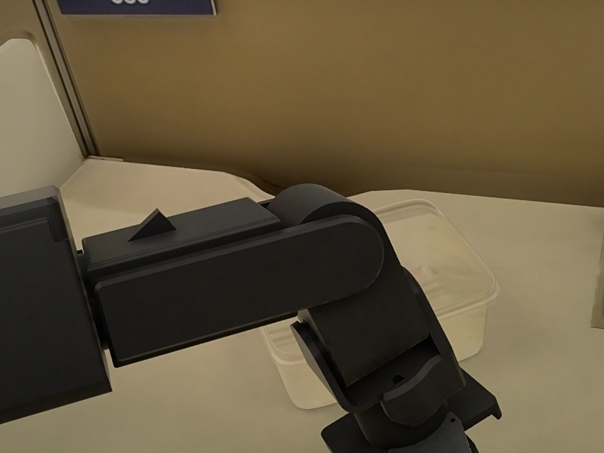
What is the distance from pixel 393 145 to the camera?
93.3 cm

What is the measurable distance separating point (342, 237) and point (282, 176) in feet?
2.087

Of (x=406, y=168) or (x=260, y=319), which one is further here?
(x=406, y=168)

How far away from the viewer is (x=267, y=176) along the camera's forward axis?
3.386 feet

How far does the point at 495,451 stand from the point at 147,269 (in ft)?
1.235

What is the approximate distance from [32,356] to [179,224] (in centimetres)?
10.5

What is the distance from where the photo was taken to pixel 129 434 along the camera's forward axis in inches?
26.60

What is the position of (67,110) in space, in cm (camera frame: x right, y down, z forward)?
(-33.6, -16.6, 108.3)

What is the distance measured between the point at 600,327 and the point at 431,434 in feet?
1.030

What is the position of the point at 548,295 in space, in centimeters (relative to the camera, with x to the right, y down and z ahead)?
(23.8, 6.7, 74.8)

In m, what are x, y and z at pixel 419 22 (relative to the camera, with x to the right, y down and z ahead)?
(0.124, -0.215, 0.828)

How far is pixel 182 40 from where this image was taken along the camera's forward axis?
94.3cm

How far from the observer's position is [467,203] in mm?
881

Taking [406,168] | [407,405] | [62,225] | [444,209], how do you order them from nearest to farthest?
1. [62,225]
2. [407,405]
3. [444,209]
4. [406,168]

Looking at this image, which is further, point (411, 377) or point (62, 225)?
point (411, 377)

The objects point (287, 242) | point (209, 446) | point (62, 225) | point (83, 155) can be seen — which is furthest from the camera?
point (83, 155)

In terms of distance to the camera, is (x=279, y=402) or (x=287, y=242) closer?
(x=287, y=242)

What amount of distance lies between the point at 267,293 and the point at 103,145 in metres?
0.780

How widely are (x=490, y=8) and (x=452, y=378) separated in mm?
471

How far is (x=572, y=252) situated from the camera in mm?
793

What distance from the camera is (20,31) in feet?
3.352

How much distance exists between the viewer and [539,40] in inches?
31.40

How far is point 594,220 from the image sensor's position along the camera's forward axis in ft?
2.716
